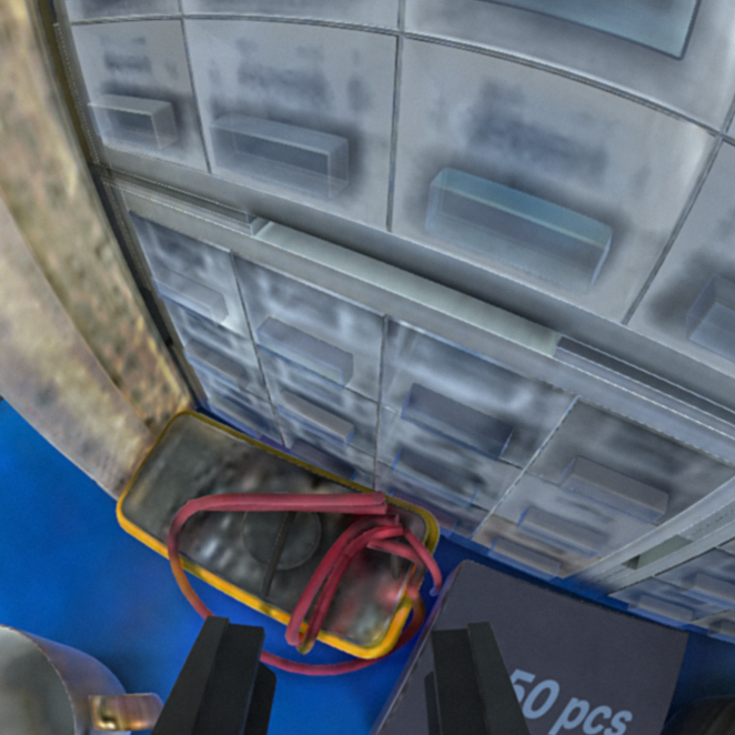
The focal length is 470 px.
**Looking at this frame, how far are the fingertips from the beige container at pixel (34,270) in meters? Roughly is fine.**
0.17

**Would the white cup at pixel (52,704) remain out ahead of the end effector after it moves 0.07 metres forward?**
nope

**Tell me if the tool tip is pointed at the spot at pixel (401,274) with no more than 0.03 metres of miss.**
nope

**Gripper-to-white cup alignment offset, please. In meters, please. Roughly is fine.**
0.19 left, then 0.17 down

